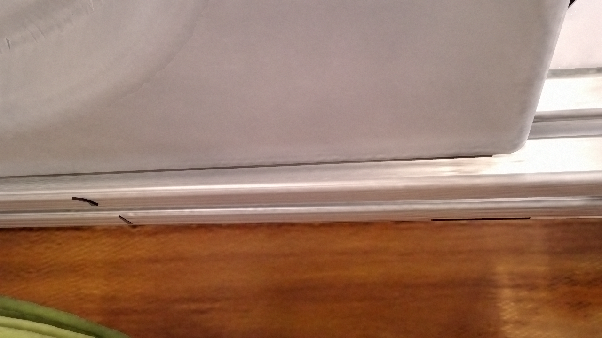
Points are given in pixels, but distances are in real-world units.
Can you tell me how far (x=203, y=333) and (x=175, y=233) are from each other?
4.4cm

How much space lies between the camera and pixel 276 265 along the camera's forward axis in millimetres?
239

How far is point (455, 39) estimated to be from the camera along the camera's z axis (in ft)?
0.43

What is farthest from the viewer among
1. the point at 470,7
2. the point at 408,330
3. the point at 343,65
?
the point at 408,330

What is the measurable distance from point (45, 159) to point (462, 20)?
15.7cm

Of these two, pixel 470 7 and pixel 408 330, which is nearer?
pixel 470 7

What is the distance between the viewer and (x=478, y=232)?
225 millimetres

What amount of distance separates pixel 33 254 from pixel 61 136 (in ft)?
0.32

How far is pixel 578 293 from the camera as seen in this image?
21.0 cm

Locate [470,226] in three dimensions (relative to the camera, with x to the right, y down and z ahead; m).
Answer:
(0.064, 0.022, 0.227)

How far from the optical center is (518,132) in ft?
0.58

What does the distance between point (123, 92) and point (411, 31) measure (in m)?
0.08

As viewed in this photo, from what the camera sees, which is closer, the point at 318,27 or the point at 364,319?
the point at 318,27

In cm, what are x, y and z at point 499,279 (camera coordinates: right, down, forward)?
(7.2, 4.0, 21.8)

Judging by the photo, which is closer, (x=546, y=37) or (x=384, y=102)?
(x=546, y=37)

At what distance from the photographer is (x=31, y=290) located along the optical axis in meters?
0.26

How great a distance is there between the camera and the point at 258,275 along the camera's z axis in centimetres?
23.9

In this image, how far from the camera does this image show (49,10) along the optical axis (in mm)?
177

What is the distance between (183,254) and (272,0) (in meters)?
0.15

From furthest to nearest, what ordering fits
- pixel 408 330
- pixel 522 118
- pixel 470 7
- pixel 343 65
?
pixel 408 330 → pixel 522 118 → pixel 343 65 → pixel 470 7

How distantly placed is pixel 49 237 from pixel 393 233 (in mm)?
152

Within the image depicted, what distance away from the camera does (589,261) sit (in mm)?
213

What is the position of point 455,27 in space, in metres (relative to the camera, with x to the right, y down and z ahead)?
(0.033, -0.030, 0.128)
